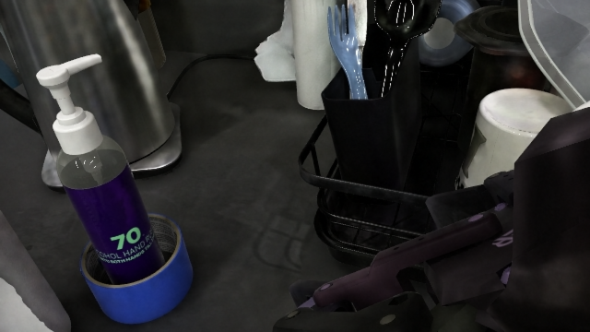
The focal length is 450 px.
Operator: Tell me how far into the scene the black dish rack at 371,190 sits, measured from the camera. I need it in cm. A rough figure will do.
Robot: ~31 centimetres
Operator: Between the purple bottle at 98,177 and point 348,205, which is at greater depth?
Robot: point 348,205
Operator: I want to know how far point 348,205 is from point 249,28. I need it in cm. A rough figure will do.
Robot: ~42 centimetres
